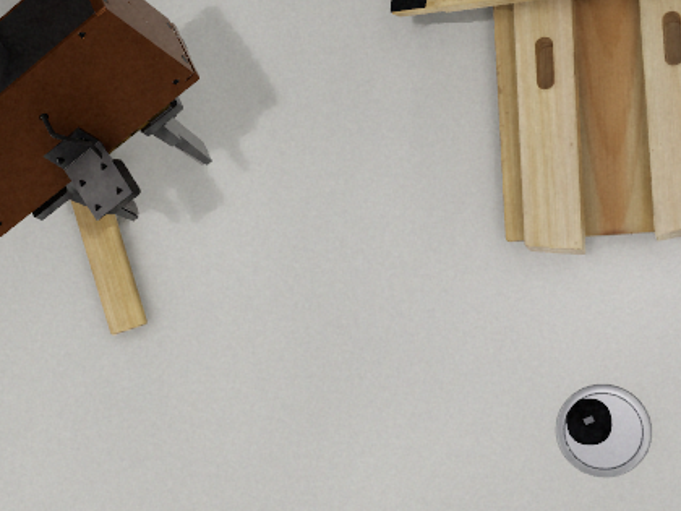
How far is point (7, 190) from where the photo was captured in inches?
26.10

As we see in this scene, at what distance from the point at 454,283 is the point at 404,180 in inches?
2.94

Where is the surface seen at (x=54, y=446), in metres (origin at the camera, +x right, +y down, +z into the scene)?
(-0.211, 0.141, 0.867)

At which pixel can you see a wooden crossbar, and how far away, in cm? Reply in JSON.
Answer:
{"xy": [124, 300], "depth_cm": 83.7}

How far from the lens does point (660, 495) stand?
74.1 centimetres

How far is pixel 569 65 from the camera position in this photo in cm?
71.0

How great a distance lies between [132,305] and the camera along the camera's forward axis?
2.741 feet

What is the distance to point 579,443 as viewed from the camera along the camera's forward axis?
753 millimetres

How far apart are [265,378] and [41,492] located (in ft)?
0.654

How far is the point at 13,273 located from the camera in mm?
876

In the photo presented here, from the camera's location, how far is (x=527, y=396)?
0.765m

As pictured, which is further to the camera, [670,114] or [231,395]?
[231,395]

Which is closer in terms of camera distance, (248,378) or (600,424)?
(600,424)

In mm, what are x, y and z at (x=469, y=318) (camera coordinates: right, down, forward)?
(83, 41, 776)

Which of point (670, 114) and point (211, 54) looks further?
point (211, 54)

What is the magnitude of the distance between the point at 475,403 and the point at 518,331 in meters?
0.054

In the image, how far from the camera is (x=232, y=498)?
0.825 metres

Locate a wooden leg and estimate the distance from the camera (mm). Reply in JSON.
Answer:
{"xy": [560, 130], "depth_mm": 711}

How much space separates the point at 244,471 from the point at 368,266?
0.552 feet
